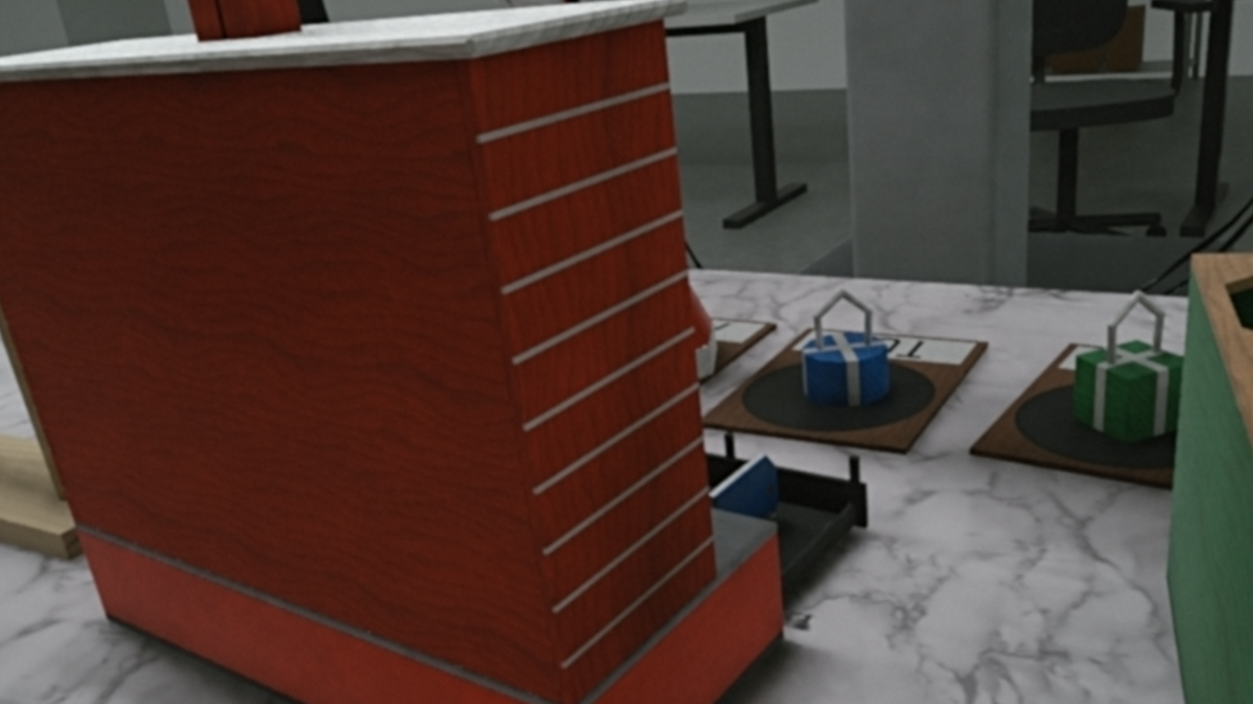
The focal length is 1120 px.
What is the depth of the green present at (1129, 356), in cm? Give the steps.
Physical size ≈ 6.9 cm
Edge pixels: (1125, 442), (1132, 294)
Size in the image = √((1132 − 1125)² + (442 − 294)²) = 148 px
Depth = focal length × physical size / size in the image = 1120 × 6.9 / 148 = 52.2 cm
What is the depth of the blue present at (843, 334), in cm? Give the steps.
Physical size ≈ 6.3 cm
Edge pixels: (841, 289), (847, 406)
Size in the image = √((847 − 841)² + (406 − 289)²) = 117 px
Depth = focal length × physical size / size in the image = 1120 × 6.3 / 117 = 60.3 cm
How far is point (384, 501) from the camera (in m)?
0.330
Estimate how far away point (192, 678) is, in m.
0.437
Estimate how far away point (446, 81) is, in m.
0.254
